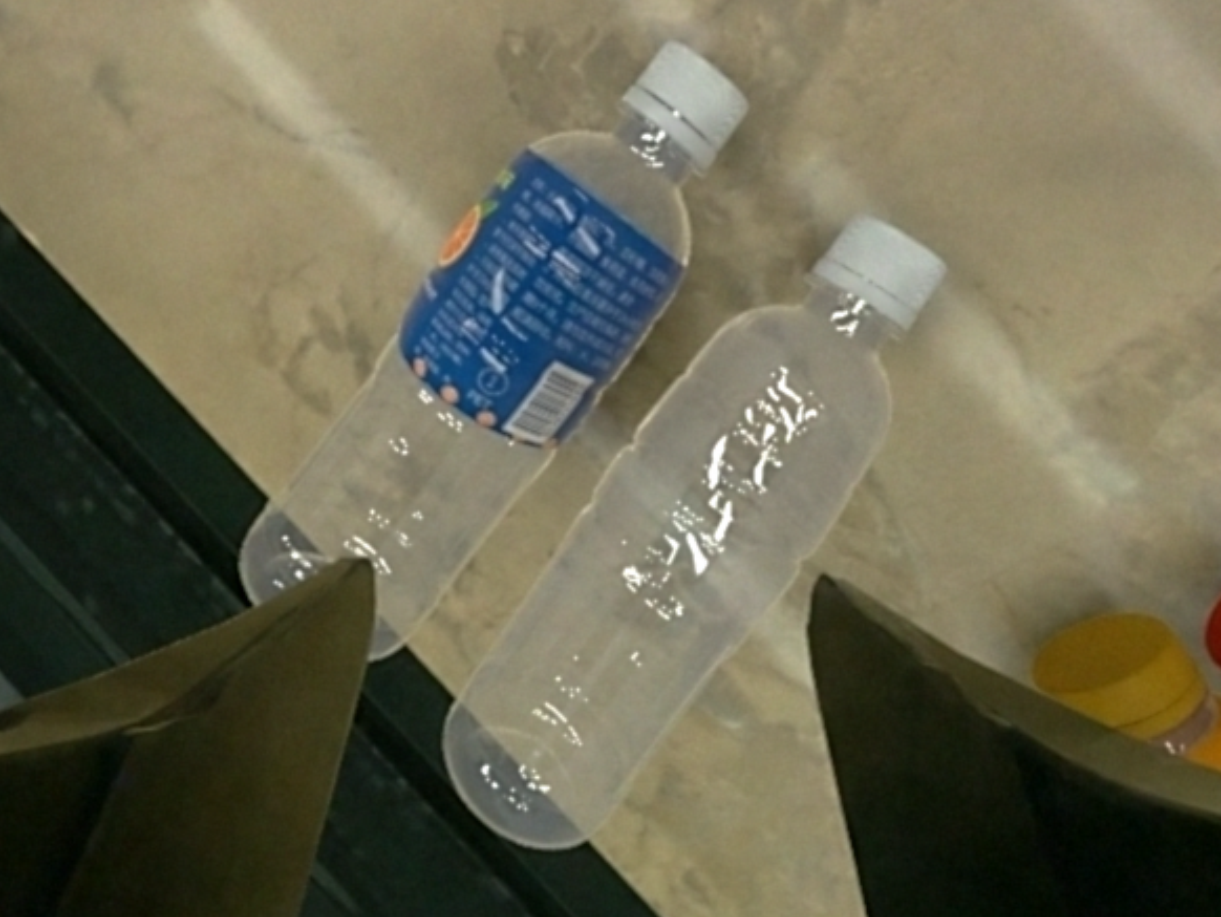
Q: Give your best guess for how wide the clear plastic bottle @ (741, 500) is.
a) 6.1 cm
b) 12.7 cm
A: a) 6.1 cm
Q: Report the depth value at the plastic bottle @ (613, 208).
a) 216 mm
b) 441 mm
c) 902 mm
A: a) 216 mm
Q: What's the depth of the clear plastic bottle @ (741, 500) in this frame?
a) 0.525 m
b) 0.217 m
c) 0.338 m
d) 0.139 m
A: b) 0.217 m
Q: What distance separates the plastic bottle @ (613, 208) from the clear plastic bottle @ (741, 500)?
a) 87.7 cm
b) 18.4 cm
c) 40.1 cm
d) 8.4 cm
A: d) 8.4 cm
